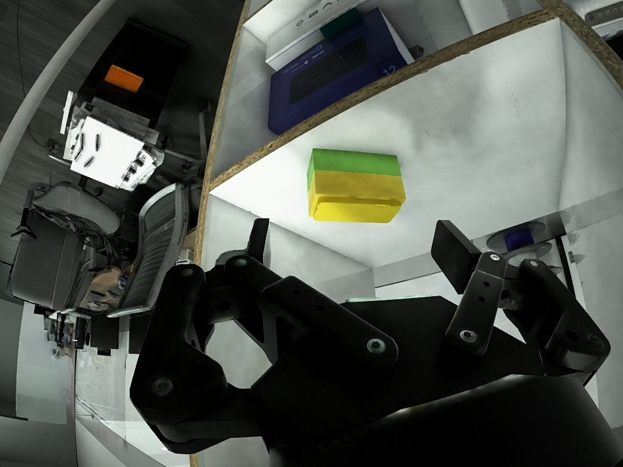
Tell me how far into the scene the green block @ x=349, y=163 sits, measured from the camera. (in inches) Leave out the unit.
8.5

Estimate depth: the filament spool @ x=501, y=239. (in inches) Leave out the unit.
34.1

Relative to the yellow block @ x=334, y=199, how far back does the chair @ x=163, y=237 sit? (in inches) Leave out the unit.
40.0

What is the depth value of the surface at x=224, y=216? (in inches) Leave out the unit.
10.6

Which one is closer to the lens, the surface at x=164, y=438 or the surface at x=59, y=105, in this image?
surface at x=164, y=438

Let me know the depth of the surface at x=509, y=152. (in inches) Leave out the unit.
8.7

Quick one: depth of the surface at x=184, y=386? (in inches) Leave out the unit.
2.4

